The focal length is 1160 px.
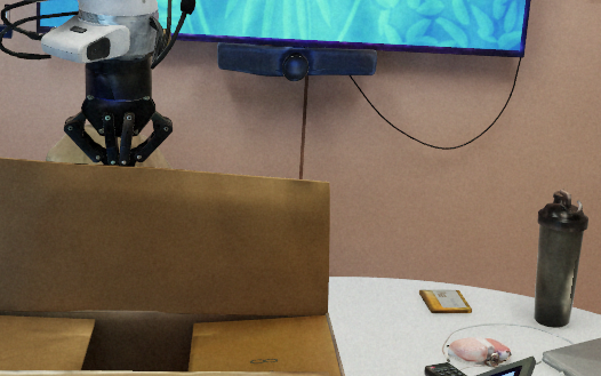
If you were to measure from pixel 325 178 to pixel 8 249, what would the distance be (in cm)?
170.3

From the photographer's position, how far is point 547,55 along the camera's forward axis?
2.992 meters

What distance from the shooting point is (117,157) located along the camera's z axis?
1.412 meters

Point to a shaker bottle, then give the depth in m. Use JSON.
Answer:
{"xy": [562, 241], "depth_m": 2.050}

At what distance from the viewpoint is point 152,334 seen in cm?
145.8

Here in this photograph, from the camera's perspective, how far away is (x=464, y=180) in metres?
3.085

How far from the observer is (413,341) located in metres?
2.034

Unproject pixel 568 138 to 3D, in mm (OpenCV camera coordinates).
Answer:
(719, -130, 3061)

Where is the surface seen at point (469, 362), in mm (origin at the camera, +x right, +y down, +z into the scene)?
(284, 294, 1957)

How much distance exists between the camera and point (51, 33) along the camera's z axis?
52.15 inches

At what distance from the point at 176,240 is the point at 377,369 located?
604 millimetres

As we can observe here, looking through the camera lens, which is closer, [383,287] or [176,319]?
[176,319]

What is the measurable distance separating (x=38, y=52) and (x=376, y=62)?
837 mm

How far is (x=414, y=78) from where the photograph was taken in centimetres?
299.9

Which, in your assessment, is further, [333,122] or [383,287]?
[333,122]

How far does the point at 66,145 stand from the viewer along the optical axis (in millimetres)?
2367

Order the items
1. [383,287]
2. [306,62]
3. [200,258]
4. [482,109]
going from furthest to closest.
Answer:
[482,109] > [306,62] > [383,287] > [200,258]

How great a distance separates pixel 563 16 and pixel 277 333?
1.806 m
